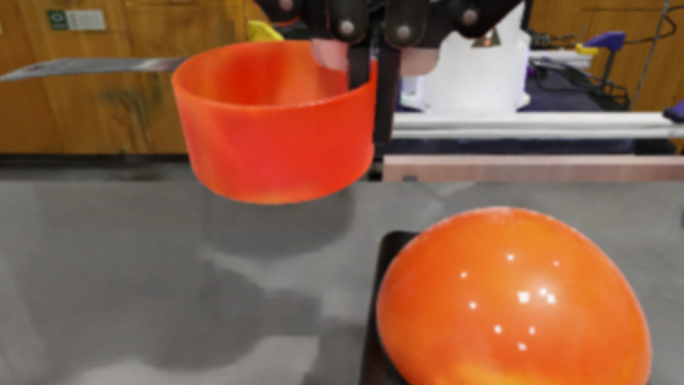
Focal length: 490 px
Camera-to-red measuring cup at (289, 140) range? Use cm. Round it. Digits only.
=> 15
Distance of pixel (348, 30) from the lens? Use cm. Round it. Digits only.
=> 14
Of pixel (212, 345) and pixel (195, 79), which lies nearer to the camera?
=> pixel (195, 79)
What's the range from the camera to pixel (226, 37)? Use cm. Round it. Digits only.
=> 189
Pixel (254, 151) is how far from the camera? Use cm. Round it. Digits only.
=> 15
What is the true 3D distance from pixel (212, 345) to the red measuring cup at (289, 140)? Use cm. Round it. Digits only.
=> 16
